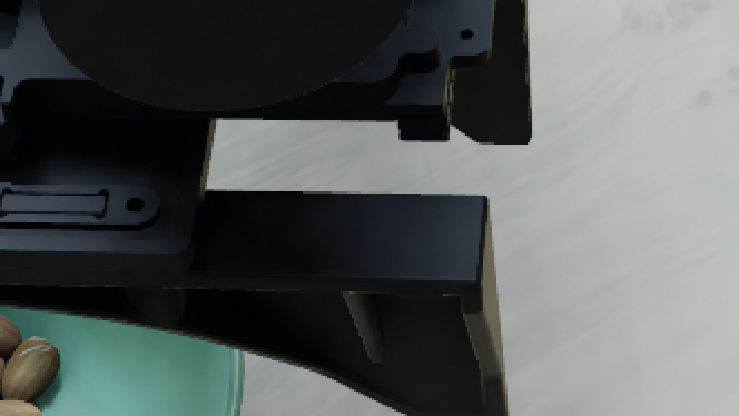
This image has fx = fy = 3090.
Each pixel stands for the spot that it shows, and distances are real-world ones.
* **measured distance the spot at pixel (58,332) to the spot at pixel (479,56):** 28.7 cm
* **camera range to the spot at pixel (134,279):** 55.0 cm
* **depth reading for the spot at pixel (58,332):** 81.5 cm
